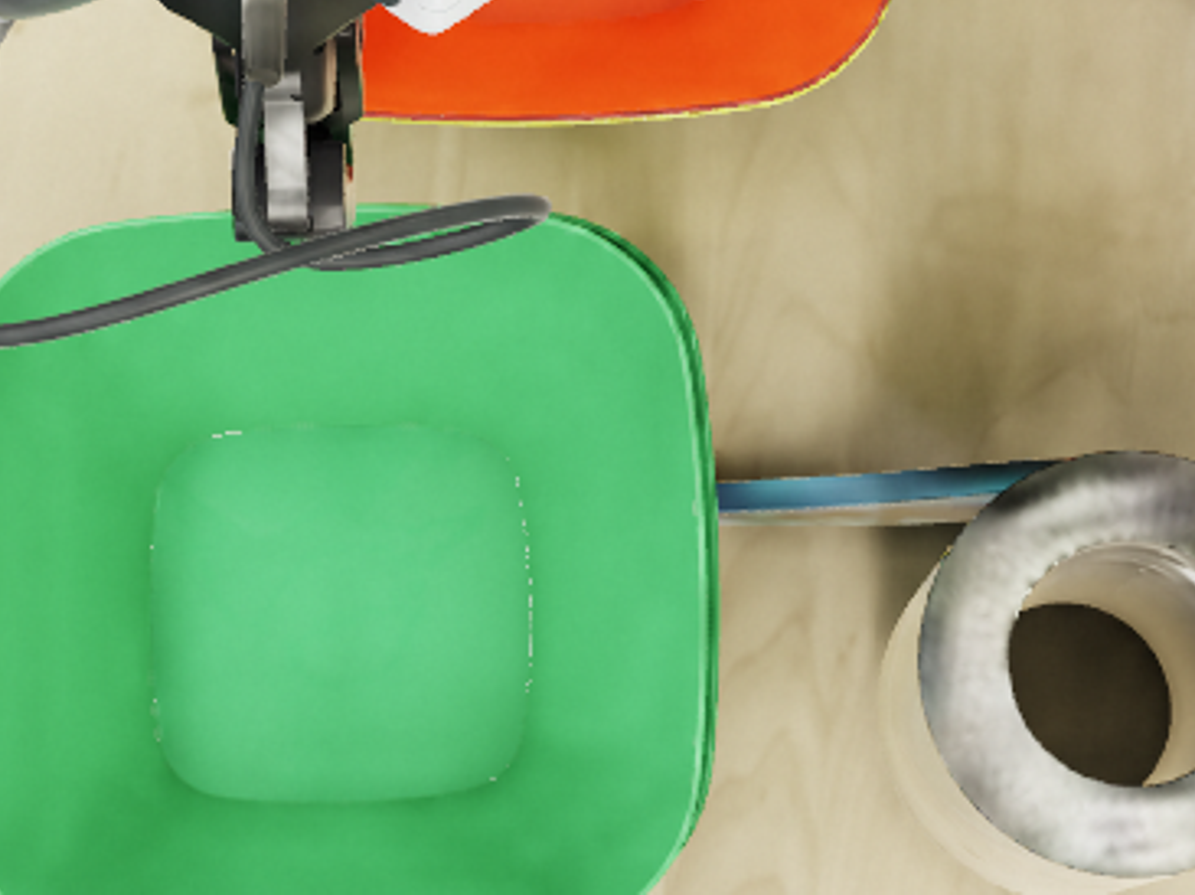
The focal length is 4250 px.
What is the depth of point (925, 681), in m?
1.063
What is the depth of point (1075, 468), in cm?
107.3
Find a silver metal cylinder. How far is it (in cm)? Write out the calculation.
Position in the image: (961, 782)
Edge pixels: (1038, 470), (1173, 875)
Span in the image = √((1173 − 1038)² + (875 − 470)²) = 427 px
Actual span ≈ 10.7 cm
Distance = focal length × actual span / span in the image = 4250 × 10.7 / 427 = 106.5 cm
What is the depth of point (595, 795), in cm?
114.8
